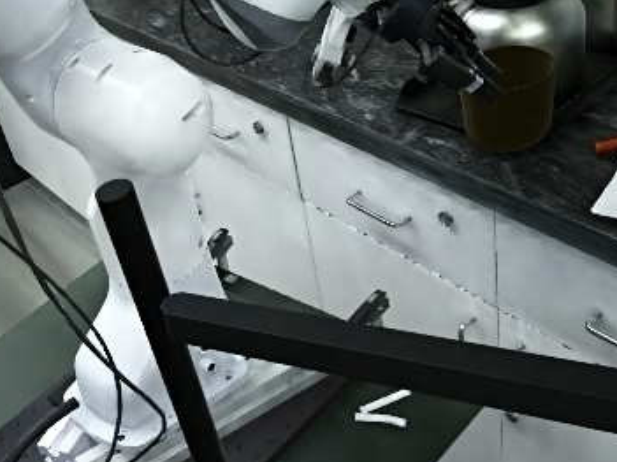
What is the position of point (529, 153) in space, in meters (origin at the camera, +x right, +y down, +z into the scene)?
(0.262, -0.092, 1.153)

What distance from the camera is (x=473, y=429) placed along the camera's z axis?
4.781ft

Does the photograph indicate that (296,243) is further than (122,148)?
Yes

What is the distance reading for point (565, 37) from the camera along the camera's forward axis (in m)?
1.169

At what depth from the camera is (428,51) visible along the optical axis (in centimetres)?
100.0

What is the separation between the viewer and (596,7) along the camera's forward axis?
1259mm

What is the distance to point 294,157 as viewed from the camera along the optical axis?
146.4 cm

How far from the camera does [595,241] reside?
1.037 metres

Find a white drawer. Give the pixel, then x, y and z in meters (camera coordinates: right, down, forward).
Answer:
(378,192), at (0.097, -0.055, 1.329)

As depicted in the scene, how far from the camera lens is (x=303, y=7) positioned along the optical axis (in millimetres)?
888

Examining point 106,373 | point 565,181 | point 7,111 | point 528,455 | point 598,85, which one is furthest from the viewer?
point 7,111

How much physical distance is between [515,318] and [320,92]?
1.380 feet

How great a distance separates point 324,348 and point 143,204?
0.346 m

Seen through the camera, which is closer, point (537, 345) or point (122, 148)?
point (122, 148)

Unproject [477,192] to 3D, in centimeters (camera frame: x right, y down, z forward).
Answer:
(20.0, -4.6, 114.7)

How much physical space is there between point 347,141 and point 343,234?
0.675 ft

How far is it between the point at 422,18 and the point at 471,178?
0.227 metres

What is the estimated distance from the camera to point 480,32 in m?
1.175
